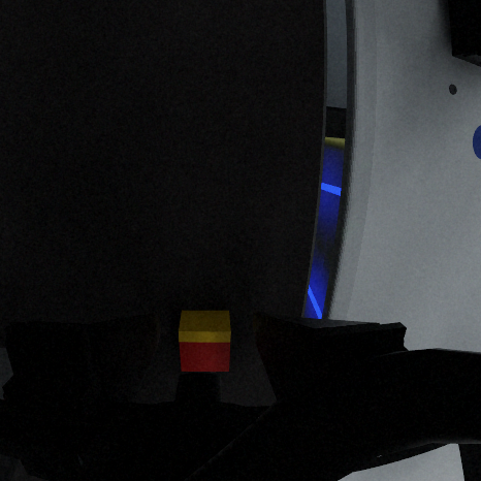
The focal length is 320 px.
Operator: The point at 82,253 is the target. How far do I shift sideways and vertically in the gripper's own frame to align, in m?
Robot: 0.067 m left; 0.032 m up
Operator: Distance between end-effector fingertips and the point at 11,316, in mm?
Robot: ~130 mm
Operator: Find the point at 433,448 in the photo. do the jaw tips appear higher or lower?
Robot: higher
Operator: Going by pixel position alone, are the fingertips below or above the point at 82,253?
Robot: below
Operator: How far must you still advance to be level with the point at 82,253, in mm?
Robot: ~5 mm
